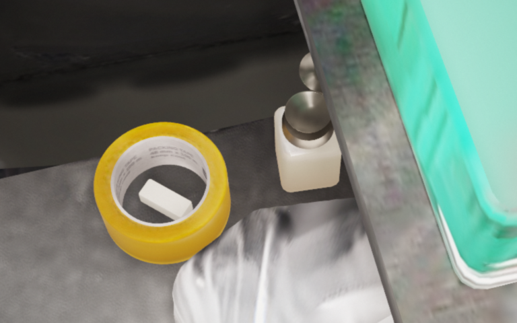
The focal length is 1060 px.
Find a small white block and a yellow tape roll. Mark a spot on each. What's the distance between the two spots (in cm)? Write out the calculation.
Small white block: at (164, 196), depth ≈ 88.8 cm
Yellow tape roll: at (187, 243), depth ≈ 84.7 cm
Offset in the image plane ≈ 4.3 cm
Depth offset = 88.8 - 84.7 = 4.1 cm
Distance = √(offset in the image plane² + depth offset²) = √(4.3² + 4.1²) = 5.9 cm
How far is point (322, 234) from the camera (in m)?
0.781
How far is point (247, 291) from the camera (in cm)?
76.1
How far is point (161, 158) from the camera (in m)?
0.906
